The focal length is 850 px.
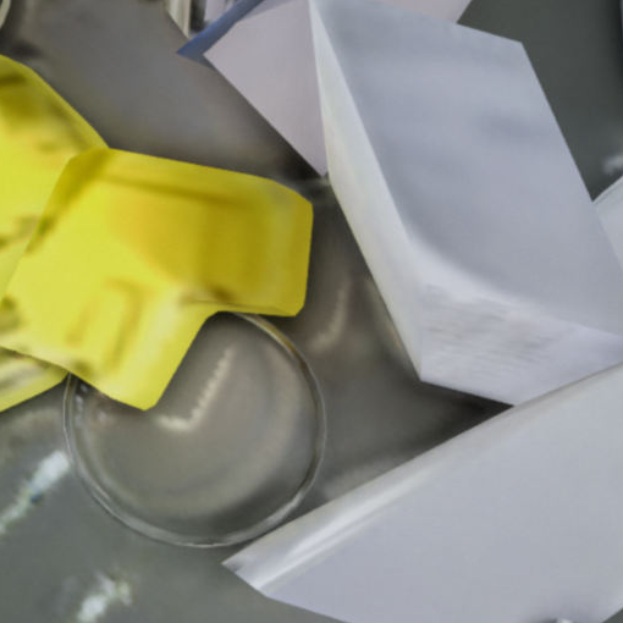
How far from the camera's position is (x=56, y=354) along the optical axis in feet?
0.68

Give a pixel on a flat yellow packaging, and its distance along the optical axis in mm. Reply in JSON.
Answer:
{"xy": [167, 259], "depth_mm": 217}

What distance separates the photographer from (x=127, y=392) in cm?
20.7

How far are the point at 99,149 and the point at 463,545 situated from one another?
14.5cm

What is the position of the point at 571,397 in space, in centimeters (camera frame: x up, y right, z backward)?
(-1.4, 4.4, -14.5)

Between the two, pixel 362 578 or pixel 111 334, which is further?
pixel 111 334

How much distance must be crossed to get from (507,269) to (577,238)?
0.55 inches

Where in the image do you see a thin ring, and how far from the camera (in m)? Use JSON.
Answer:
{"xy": [309, 478], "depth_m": 0.219}

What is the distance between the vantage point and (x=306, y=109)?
21.2 centimetres

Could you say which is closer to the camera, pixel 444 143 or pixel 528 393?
pixel 444 143

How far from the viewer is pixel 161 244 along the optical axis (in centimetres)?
21.8

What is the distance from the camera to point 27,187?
0.22m

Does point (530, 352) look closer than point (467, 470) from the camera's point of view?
No

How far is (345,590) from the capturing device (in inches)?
4.99

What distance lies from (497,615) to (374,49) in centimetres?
9.4

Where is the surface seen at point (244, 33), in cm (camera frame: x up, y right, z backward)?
(6.0, -1.4, -17.9)

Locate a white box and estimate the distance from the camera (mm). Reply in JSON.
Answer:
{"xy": [475, 167], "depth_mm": 145}

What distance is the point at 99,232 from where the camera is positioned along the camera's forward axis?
8.55 inches

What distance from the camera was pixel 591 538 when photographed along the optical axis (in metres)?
0.13

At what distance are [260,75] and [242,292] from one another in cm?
5.5
